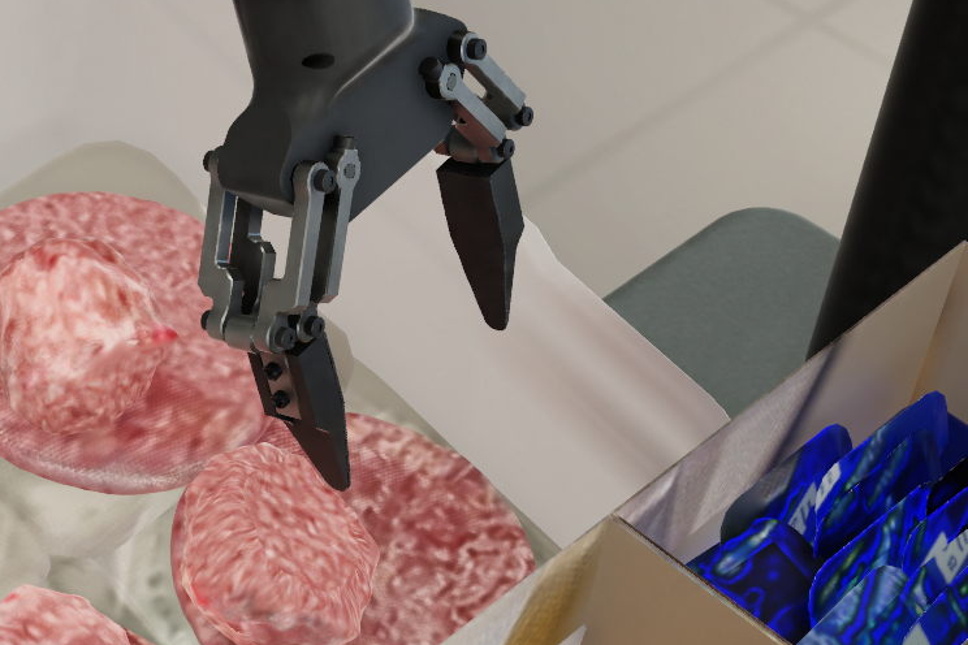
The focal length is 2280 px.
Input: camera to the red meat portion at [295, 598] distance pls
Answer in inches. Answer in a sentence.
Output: The depth of the red meat portion at [295, 598] is 30.7 inches.
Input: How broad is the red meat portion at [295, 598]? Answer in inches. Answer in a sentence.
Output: A gripper closing on the red meat portion at [295, 598] needs an opening of about 3.2 inches.
